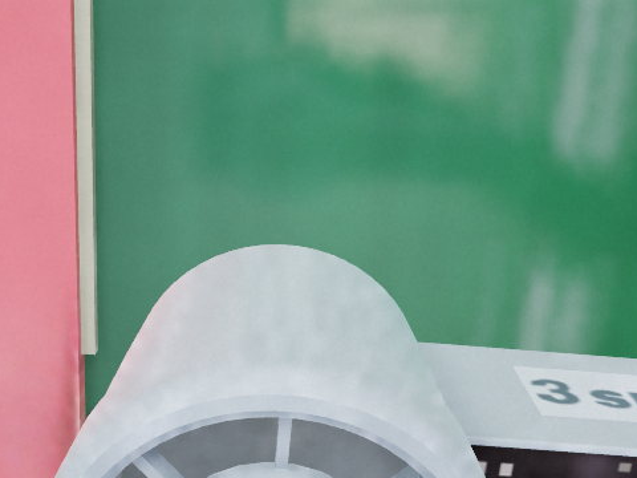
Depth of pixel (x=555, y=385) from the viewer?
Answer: 0.128 m.
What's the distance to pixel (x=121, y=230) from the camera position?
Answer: 0.256 m.
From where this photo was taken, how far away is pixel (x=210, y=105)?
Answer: 0.245 m.
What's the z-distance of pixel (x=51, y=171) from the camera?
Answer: 0.241 m.
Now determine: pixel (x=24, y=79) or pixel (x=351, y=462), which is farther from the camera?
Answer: Pixel (x=24, y=79).
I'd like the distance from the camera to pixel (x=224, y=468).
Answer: 0.116 m.
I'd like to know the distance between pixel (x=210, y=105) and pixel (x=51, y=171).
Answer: 0.052 m.
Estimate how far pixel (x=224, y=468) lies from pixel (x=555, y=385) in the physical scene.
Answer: 0.053 m.
